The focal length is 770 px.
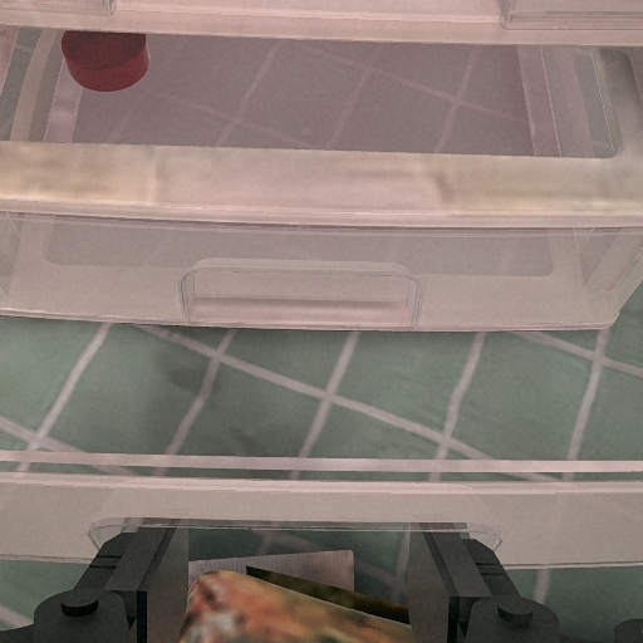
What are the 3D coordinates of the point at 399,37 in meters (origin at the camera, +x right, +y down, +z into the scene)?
(0.015, -0.056, 0.152)

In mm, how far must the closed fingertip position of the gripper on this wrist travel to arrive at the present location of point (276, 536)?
82

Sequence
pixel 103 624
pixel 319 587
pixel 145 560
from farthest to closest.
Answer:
pixel 319 587, pixel 145 560, pixel 103 624

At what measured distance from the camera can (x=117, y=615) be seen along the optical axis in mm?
105

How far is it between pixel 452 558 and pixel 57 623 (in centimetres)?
6.3

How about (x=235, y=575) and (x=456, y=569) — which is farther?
(x=235, y=575)

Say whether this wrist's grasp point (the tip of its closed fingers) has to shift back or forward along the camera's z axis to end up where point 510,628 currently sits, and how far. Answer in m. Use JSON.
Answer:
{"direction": "back", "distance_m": 0.044}

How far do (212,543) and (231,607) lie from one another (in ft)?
0.191

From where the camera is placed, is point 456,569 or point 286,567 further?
point 286,567

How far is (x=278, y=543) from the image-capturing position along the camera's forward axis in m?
0.227

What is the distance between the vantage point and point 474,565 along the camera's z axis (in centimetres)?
12.6

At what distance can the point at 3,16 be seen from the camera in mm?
149

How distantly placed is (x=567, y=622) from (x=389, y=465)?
13.9 centimetres

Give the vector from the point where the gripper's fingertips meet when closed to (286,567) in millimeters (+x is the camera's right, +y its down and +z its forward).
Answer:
(-6, 23, 72)

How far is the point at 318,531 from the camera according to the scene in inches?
9.01

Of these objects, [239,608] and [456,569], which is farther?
[239,608]

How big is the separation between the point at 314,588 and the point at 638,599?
0.101 meters

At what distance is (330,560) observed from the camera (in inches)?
8.72

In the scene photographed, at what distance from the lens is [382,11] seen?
148 millimetres

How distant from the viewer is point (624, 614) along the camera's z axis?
22.2cm

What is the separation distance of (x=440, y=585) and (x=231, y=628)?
6.2 centimetres

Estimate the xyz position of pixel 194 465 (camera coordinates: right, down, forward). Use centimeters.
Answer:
(-1.8, 2.1, 11.2)

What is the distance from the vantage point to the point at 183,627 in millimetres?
169

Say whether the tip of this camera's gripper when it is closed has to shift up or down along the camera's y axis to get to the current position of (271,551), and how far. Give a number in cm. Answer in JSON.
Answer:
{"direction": "down", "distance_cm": 2.0}

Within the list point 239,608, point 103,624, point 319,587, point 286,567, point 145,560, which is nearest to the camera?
point 103,624

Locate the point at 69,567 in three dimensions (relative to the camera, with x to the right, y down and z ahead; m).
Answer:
(-0.073, 0.071, 0.222)

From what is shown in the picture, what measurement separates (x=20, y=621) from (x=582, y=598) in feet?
0.524
